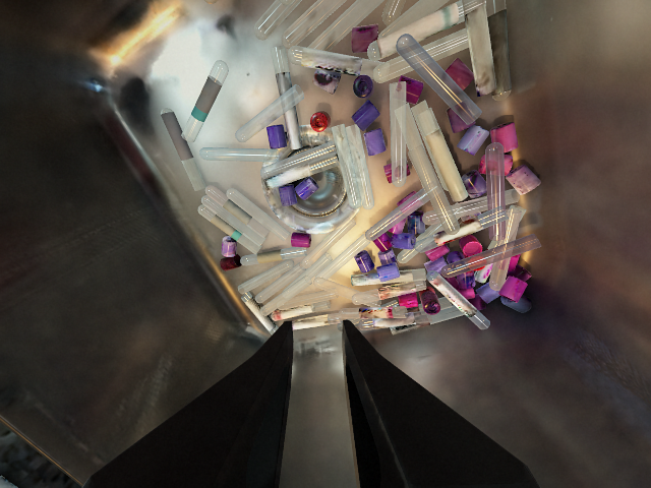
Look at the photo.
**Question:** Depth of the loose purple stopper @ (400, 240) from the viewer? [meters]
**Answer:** 0.248 m.

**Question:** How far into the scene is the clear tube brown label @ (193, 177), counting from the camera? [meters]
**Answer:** 0.260 m.

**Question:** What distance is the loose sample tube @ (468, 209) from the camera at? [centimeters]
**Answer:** 21.8 cm.

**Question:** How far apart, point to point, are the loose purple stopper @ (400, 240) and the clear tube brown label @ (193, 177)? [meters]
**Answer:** 0.213 m.

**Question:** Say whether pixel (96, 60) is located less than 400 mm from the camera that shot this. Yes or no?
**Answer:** Yes.

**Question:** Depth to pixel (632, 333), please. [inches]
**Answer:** 6.4 in.

